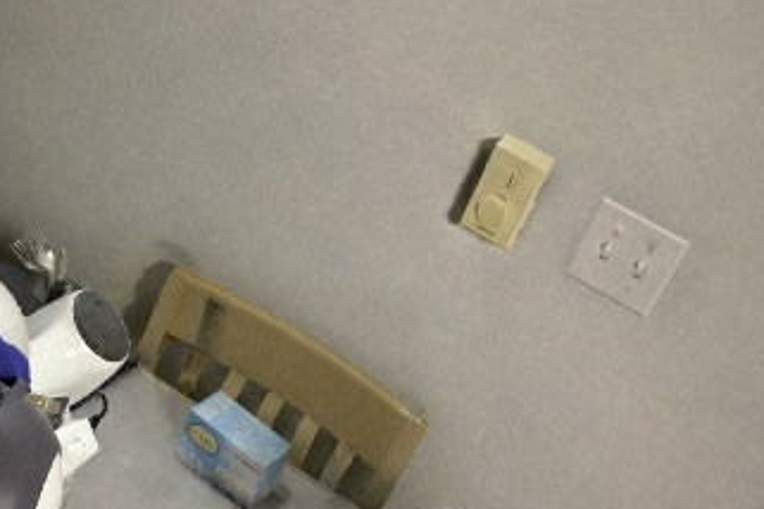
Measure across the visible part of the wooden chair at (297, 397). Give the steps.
Actual size ≈ 41.8 cm
Edge pixels: (154, 305), (406, 468)
Apparent size = √((406 - 154)² + (468 - 305)²) = 300 px
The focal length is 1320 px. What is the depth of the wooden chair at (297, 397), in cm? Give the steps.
Distance from the camera = focal length × actual size / apparent size = 1320 × 41.8 / 300 = 183.9 cm
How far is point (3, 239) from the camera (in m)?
2.114
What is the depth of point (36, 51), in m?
1.919
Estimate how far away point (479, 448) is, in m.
1.804
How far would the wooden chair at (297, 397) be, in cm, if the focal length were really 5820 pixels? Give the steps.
Distance from the camera = focal length × actual size / apparent size = 5820 × 41.8 / 300 = 810.9 cm
